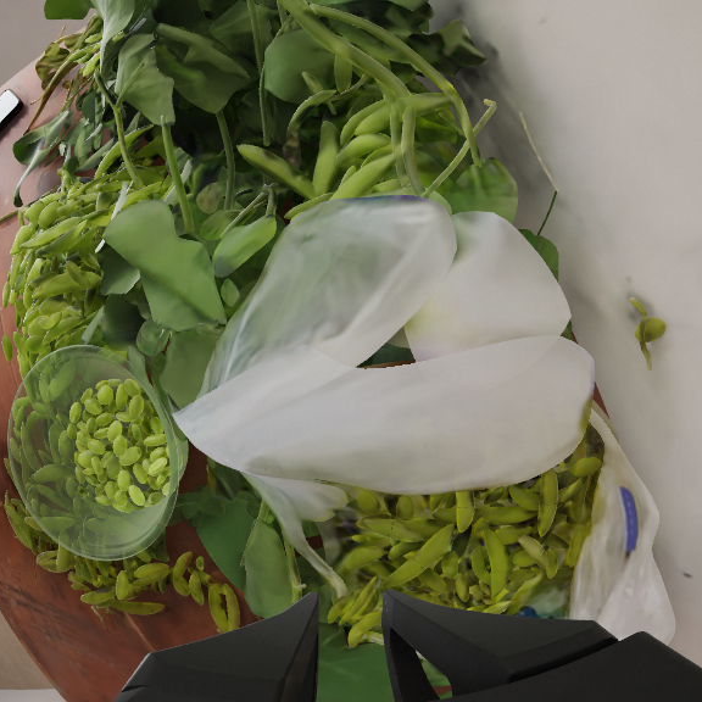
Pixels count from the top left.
- How far sideways must you move the gripper to be aligned with the green edamame pod at <441, 540>?
A) 5.5 centimetres right
B) 5.5 centimetres left
- A) 5.5 centimetres right
- Measure how far pixel <399, 572> is from the gripper's fingertips.
A) 17.1 centimetres
B) 2.7 centimetres
C) 5.0 centimetres
D) 9.2 centimetres
- D) 9.2 centimetres
- Horizontal and vertical move so the jaws point at the clear plastic bowl at <56, 490>?
A) 17.2 centimetres right, 0.4 centimetres up
B) 17.2 centimetres left, 0.4 centimetres up
- B) 17.2 centimetres left, 0.4 centimetres up
- If I'm looking through this camera, how far away is the green edamame pod at <441, 540>?
A) 68.2 centimetres
B) 17.3 centimetres
C) 34.4 centimetres
- B) 17.3 centimetres
